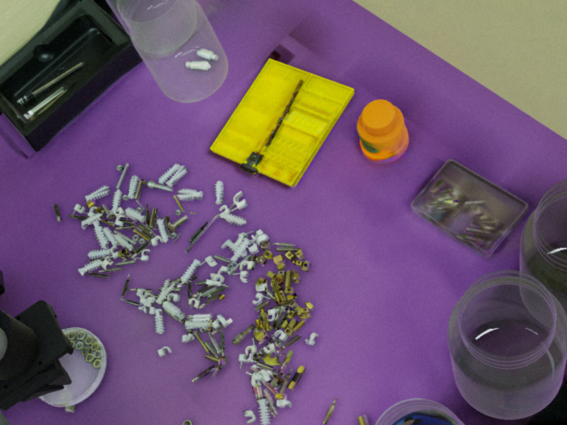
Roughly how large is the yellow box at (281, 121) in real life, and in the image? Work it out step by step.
True size ≈ 14.7 cm
Opposite edges: (248, 174), (312, 73)
Apparent size = √((312 − 248)² + (174 − 73)²) = 120 px
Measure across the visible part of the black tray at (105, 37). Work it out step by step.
True size ≈ 18.6 cm
Opposite edges: (7, 118), (119, 25)
Apparent size = √((119 − 7)² + (118 − 25)²) = 146 px
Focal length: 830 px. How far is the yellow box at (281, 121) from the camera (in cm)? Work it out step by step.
Depth = focal length × true size ÷ apparent size = 830 × 14.7 ÷ 120 = 101.7 cm
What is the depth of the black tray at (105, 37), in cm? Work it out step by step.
Depth = focal length × true size ÷ apparent size = 830 × 18.6 ÷ 146 = 105.7 cm
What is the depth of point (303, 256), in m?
0.912
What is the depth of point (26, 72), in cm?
108.8
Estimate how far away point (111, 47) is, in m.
1.045
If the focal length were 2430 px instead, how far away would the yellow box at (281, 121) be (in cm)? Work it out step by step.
Depth = focal length × true size ÷ apparent size = 2430 × 14.7 ÷ 120 = 297.7 cm
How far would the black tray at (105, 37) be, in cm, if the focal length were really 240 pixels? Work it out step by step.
Depth = focal length × true size ÷ apparent size = 240 × 18.6 ÷ 146 = 30.6 cm
